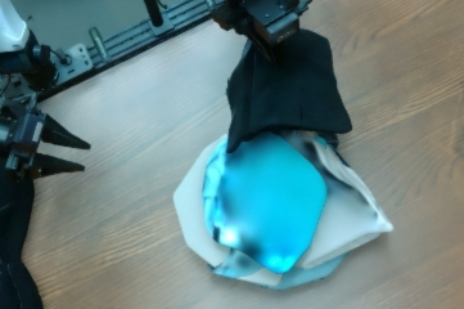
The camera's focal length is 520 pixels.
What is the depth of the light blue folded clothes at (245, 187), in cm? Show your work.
Actual size ≈ 19.2 cm
Edge pixels: (205, 166), (317, 225)
Size in pixels = √((317 - 205)² + (225 - 166)²) = 127 px
Depth = focal length · actual size / size in pixels = 520 · 19.2 / 127 = 78.6 cm
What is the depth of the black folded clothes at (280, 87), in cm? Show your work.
Actual size ≈ 16.0 cm
Edge pixels: (227, 97), (336, 78)
Size in pixels = √((336 - 227)² + (97 - 78)²) = 111 px
Depth = focal length · actual size / size in pixels = 520 · 16.0 / 111 = 75.0 cm
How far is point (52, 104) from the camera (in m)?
1.043
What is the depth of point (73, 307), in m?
0.863
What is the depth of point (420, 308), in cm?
76.7
